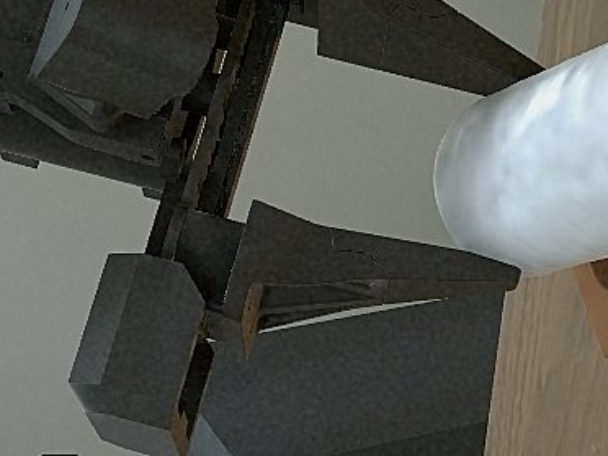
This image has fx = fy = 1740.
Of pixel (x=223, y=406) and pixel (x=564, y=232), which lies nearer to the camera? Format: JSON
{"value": "pixel (x=564, y=232)"}
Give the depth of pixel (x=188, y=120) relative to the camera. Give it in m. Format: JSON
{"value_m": 0.486}
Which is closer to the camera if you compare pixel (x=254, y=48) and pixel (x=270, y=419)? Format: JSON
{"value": "pixel (x=254, y=48)"}
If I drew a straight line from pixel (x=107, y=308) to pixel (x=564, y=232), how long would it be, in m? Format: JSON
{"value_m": 0.112}
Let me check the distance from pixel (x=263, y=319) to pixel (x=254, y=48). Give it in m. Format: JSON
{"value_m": 0.073}
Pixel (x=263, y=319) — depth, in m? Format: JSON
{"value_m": 0.473}
